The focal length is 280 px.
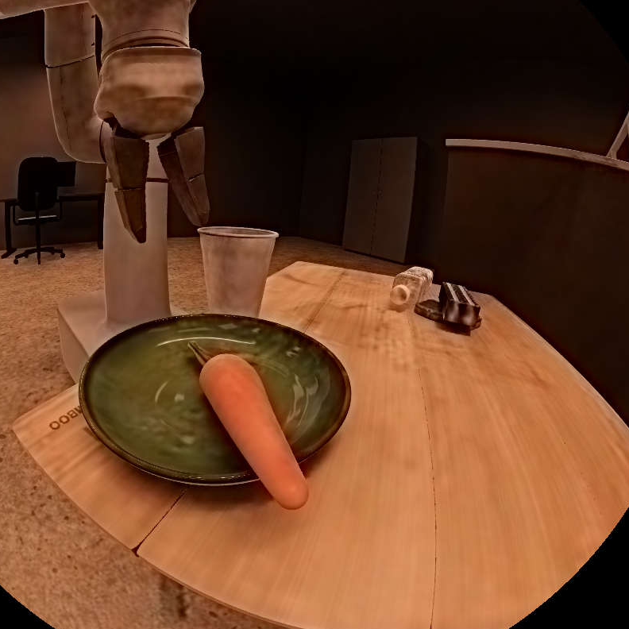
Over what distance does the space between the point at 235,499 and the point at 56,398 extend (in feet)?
0.56

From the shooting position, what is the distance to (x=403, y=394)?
261 mm

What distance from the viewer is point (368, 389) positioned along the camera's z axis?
0.26 meters

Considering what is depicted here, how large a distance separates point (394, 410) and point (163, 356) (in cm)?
21.4

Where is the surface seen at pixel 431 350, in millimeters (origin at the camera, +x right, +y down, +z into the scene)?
(157, 50, 359)

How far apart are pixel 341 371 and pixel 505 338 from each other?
377mm

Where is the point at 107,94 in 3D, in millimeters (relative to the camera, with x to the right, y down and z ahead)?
(-145, -156, 118)

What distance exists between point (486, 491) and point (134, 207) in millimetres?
337

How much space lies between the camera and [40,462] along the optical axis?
10.3 cm

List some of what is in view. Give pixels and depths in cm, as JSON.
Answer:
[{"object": "translucent cup", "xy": [235, 256], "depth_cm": 30.0}, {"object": "orange tapered cylinder", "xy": [225, 391], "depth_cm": 14.8}]

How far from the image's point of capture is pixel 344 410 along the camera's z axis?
170 mm

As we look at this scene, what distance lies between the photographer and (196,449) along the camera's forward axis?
6.06 inches

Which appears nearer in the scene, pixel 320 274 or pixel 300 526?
pixel 300 526

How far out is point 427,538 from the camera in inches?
4.73

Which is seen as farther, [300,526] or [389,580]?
[300,526]

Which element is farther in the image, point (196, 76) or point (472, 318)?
point (472, 318)

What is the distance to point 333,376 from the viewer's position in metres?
0.22

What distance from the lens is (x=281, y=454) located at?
103 mm
